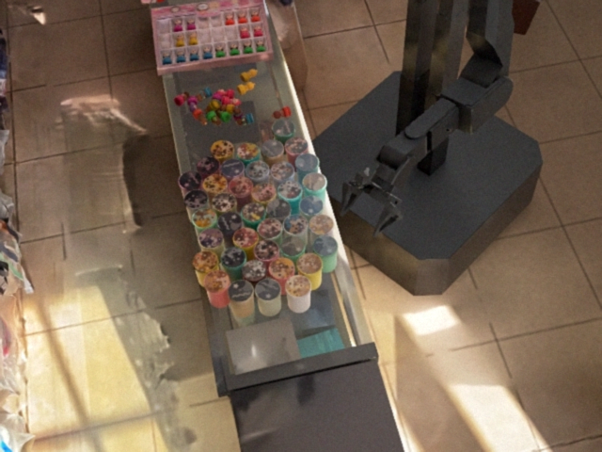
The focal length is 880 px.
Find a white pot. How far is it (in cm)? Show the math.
Location: (299, 308)
Edges: (287, 304), (310, 302)
Apparent size = sqrt((310 - 287)**2 + (304 - 302)**2) = 23 px
Physical size ~ 4.3 cm
Depth = focal length * physical size / apparent size = 880 * 4.3 / 23 = 164.5 cm
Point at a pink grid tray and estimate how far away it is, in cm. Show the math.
Location: (208, 11)
Edges: (153, 42), (267, 26)
Apparent size = sqrt((267 - 153)**2 + (42 - 26)**2) = 115 px
Physical size ~ 27.7 cm
Depth = focal length * physical size / apparent size = 880 * 27.7 / 115 = 212.0 cm
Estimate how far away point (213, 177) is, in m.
1.806
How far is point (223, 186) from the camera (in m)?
1.791
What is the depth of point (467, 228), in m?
2.625
